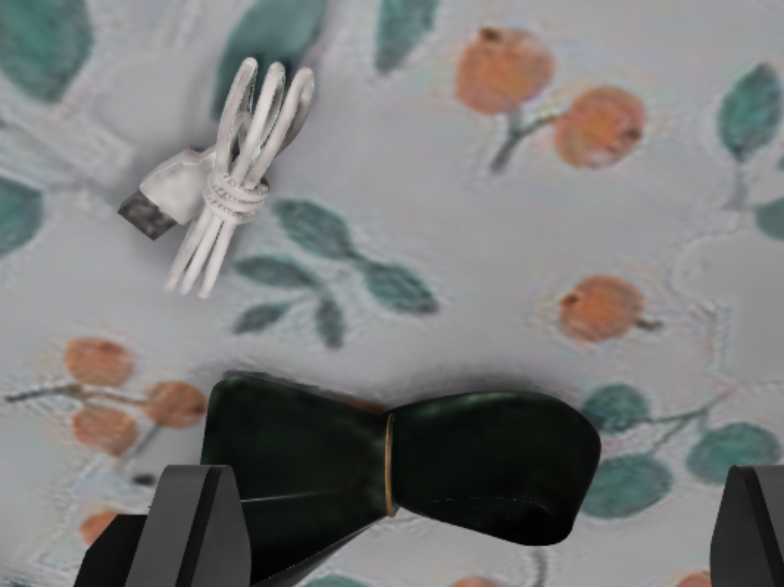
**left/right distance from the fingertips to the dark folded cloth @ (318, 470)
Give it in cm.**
Probably 4.6 cm left.

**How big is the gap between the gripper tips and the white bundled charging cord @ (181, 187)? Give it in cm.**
Around 15.9 cm, I'd say.

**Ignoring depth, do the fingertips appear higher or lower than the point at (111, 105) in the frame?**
In the frame, the fingertips appear lower than the point at (111, 105).

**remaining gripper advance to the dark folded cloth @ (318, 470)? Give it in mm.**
119 mm.

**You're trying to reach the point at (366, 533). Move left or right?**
Left, no doubt.

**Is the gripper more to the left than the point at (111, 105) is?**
no

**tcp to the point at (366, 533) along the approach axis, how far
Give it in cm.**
Estimated 14.8 cm.

